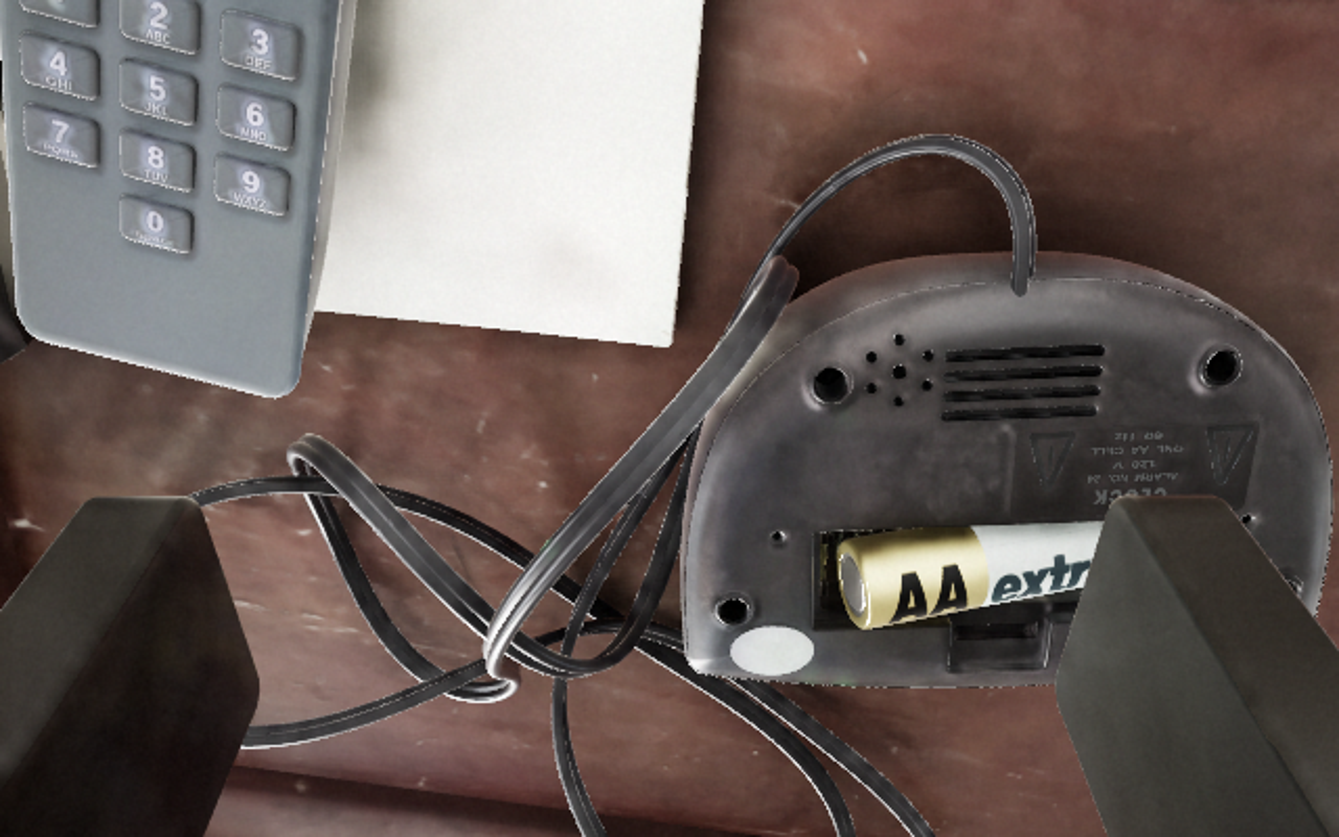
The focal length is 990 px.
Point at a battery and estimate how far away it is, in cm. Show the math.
Pixel: (871, 578)
Edge pixels: (966, 527), (981, 606)
Size in pixels = sqrt((981 - 966)^2 + (606 - 527)^2) = 80 px
Actual size ≈ 1.2 cm
Distance from the camera = focal length * actual size / size in pixels = 990 * 1.2 / 80 = 14.8 cm
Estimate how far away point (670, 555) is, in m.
0.185
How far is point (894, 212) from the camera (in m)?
0.168
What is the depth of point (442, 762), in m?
0.249
